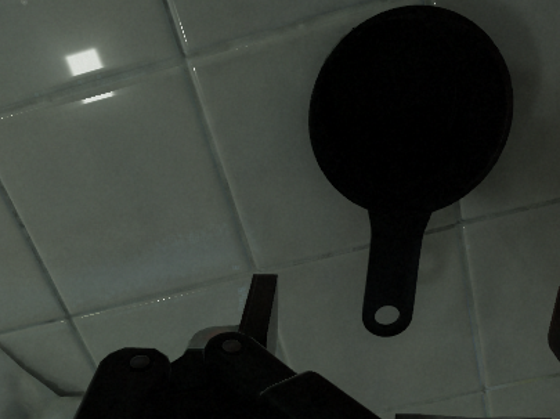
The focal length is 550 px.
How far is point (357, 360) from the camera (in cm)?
32.7
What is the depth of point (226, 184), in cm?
28.1
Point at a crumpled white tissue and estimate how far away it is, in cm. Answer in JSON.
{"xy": [11, 416], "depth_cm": 33.2}
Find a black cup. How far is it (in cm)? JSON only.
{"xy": [423, 93], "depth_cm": 25.9}
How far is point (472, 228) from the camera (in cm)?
29.1
